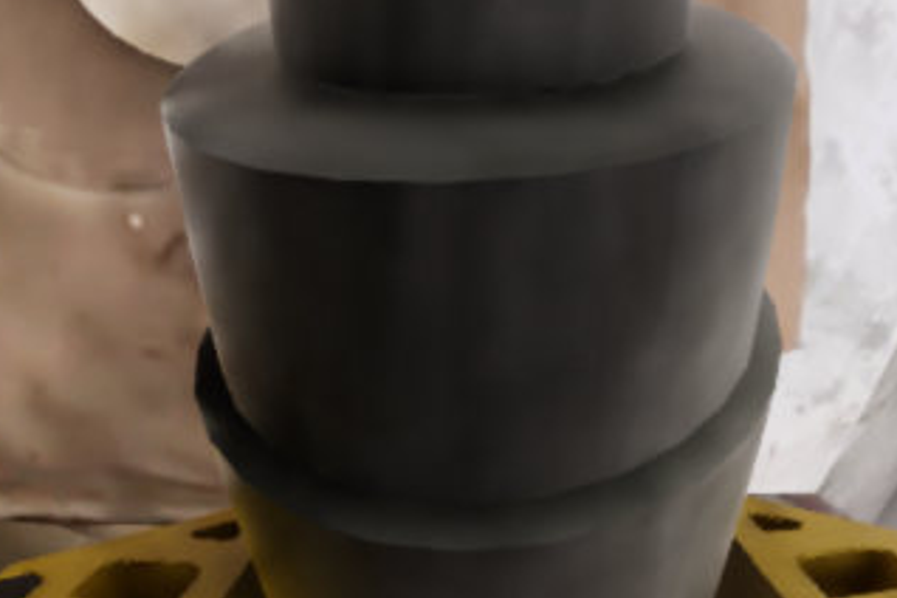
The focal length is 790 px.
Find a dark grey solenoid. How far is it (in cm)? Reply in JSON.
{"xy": [458, 517], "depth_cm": 4.7}
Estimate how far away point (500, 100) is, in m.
0.042
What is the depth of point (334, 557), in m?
0.049
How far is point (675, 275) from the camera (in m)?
0.042
